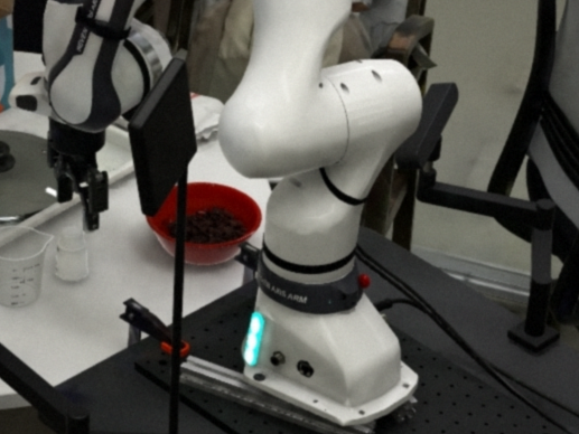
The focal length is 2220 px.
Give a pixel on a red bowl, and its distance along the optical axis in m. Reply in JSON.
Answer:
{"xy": [206, 194], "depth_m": 3.189}

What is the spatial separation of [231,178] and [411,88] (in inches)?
31.11

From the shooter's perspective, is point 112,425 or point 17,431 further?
point 17,431

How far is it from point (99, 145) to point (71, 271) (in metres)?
0.209

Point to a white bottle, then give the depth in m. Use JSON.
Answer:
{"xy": [72, 256], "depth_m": 3.042}

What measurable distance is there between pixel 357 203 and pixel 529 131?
1.290 meters

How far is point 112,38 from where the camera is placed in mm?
2689

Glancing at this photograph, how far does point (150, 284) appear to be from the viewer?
3.070 metres

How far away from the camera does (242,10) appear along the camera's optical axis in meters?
3.764

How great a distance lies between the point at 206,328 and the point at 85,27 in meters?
0.414

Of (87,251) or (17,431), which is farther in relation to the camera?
(17,431)

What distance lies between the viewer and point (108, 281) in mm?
3071

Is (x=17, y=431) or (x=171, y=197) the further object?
(x=17, y=431)

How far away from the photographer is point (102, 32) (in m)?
2.688

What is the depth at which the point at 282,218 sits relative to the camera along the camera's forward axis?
258.4cm

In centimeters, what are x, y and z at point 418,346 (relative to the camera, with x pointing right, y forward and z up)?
(16.4, 282.3, -16.4)

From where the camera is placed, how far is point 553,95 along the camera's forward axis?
12.295 feet

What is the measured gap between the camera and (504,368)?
2819 millimetres

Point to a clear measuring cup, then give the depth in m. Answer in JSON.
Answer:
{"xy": [25, 267], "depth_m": 2.964}

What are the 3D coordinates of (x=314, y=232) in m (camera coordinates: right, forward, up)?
(0.029, 2.573, -0.017)
